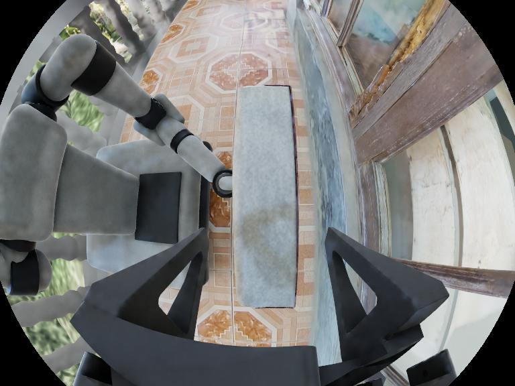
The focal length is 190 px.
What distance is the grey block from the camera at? 0.127 metres
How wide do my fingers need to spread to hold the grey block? 0.047 metres
